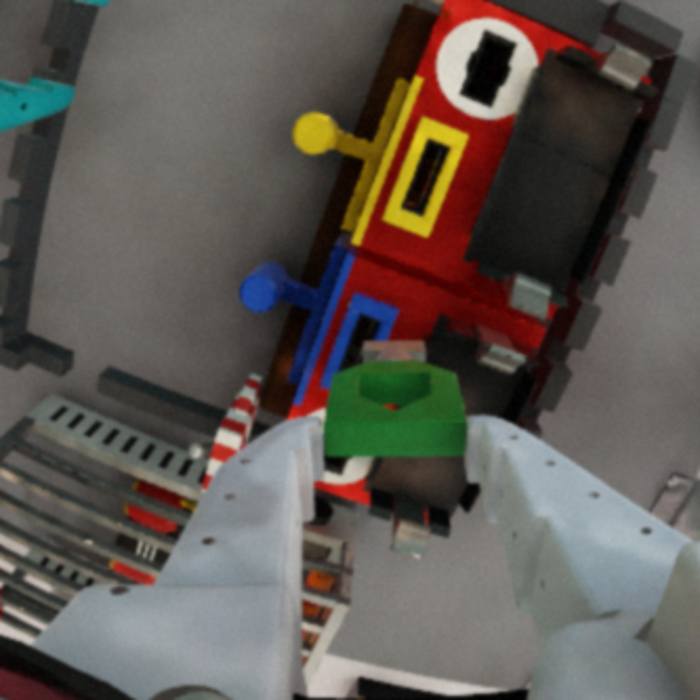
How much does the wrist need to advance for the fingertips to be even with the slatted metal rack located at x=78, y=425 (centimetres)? 8.9cm from the fingertips.
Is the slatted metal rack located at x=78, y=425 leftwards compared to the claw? yep
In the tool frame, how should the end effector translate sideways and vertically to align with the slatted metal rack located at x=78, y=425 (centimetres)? The gripper should go 11.5cm left and 5.4cm down.
